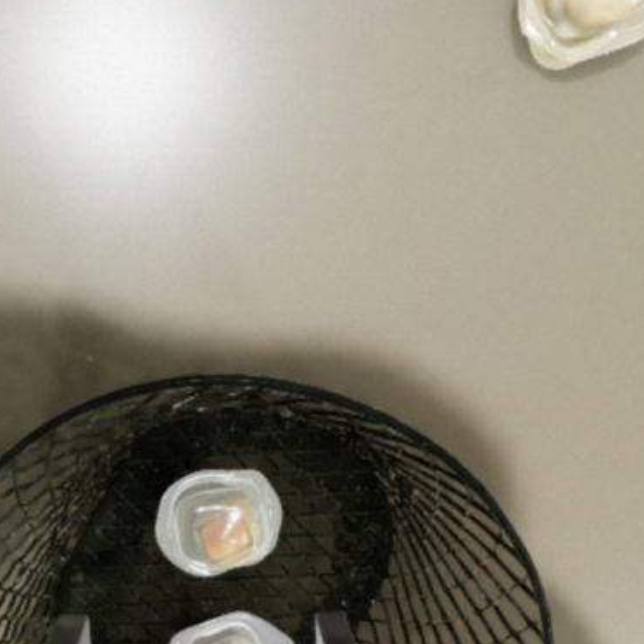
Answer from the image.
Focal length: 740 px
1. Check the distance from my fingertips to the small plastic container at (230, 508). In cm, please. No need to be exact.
7 cm
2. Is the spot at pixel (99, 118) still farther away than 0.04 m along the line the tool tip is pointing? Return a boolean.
true
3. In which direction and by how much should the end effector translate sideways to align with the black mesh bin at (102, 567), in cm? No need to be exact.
left: 4 cm
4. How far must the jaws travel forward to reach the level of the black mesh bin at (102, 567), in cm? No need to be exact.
10 cm
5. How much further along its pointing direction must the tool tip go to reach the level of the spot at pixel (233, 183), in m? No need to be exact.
0.10 m
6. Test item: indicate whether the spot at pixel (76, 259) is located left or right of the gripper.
left
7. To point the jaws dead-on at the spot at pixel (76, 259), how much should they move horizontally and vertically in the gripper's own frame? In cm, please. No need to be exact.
left: 5 cm, up: 9 cm
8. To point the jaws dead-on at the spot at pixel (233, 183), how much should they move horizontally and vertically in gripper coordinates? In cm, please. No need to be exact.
right: 1 cm, up: 12 cm
